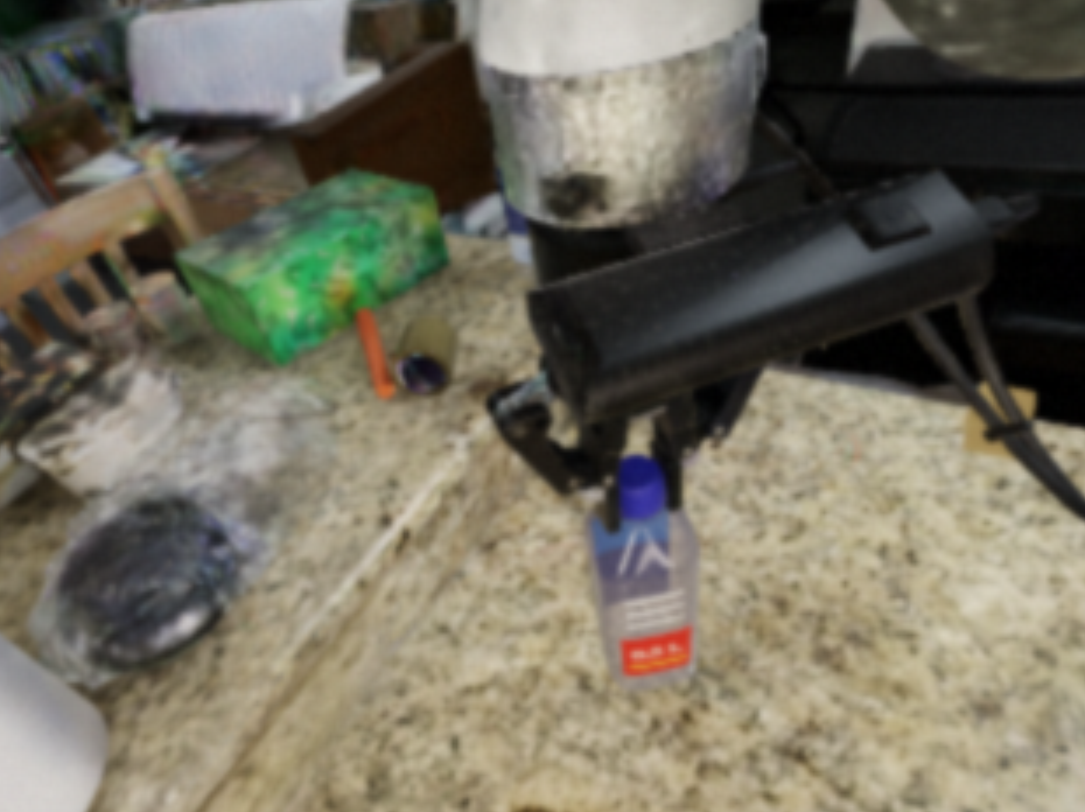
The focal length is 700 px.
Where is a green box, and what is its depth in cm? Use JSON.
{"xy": [302, 260], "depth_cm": 66.6}
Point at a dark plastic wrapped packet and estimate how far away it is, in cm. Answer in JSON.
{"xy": [131, 572], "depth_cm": 49.0}
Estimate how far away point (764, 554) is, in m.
0.588
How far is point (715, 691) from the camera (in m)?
0.516
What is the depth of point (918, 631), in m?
0.518
